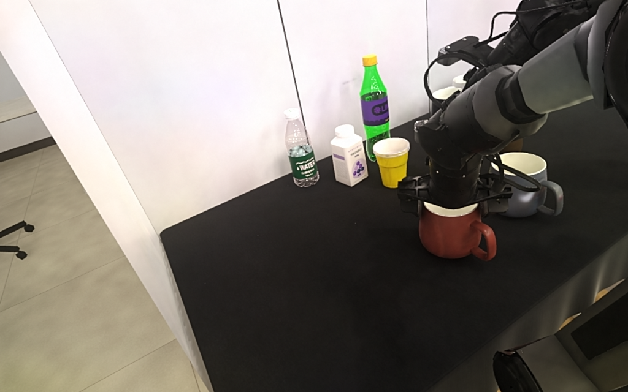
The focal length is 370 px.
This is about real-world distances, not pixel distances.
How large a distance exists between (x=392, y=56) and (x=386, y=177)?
372 millimetres

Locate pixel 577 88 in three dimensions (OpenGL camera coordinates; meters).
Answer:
(0.139, 0.057, -0.194)

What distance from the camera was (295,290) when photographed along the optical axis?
23.19 inches

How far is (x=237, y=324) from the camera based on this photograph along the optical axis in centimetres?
55.2

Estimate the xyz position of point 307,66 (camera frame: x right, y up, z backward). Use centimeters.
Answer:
(-1.5, 29.8, -84.4)

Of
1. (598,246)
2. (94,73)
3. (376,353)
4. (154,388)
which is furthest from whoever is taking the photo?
(154,388)

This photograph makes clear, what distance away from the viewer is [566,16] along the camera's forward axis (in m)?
0.463

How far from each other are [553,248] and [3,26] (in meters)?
0.720

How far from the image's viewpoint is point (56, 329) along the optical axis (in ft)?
5.581

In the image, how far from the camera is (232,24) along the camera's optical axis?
72.7 cm

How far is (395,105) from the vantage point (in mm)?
1022

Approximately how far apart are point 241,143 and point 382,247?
1.332ft

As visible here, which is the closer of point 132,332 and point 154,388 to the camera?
point 154,388

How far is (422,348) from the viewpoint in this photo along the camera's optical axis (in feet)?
1.520

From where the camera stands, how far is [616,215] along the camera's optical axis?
593mm

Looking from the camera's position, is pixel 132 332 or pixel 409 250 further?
pixel 132 332

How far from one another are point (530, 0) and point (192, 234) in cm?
70.9
